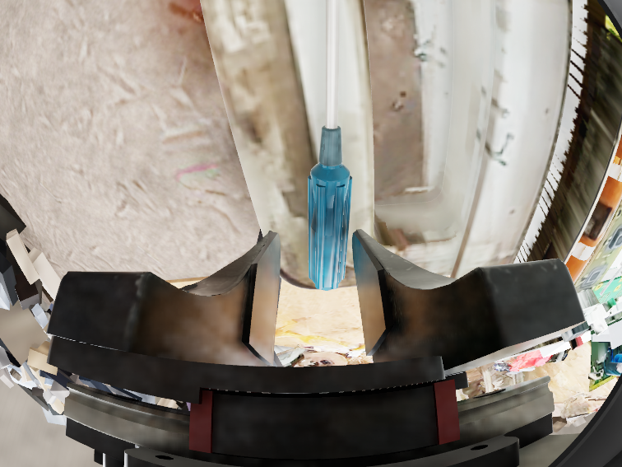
Of point (398, 296) and point (353, 198), the one in front from the camera's view is point (398, 296).
Of the two, the blue handled screwdriver at pixel (322, 217) and point (215, 308), the farther is the blue handled screwdriver at pixel (322, 217).
The distance of point (518, 158) from the blue handled screwdriver at pixel (322, 217) is about 11.2cm.
The camera sees point (250, 265) at a depth of 9.7cm.
The camera depth at point (530, 163) is 11.8cm.
The range from the camera to point (518, 158) is 11.7cm.
